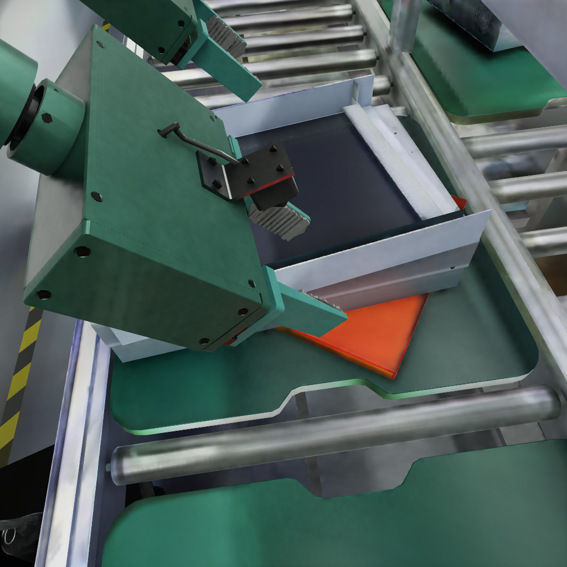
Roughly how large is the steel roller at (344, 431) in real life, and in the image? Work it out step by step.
Real size ≈ 48.9 cm
Opposite edges: (105, 468), (560, 399)
Apparent size = √((560 − 105)² + (468 − 399)²) = 460 px
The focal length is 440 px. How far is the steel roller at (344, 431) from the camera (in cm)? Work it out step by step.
Depth = focal length × real size / apparent size = 440 × 48.9 / 460 = 46.8 cm
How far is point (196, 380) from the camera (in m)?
0.493
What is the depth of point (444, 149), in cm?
69.9
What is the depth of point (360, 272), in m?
0.434
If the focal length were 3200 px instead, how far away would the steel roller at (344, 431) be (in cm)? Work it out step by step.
Depth = focal length × real size / apparent size = 3200 × 48.9 / 460 = 340.2 cm
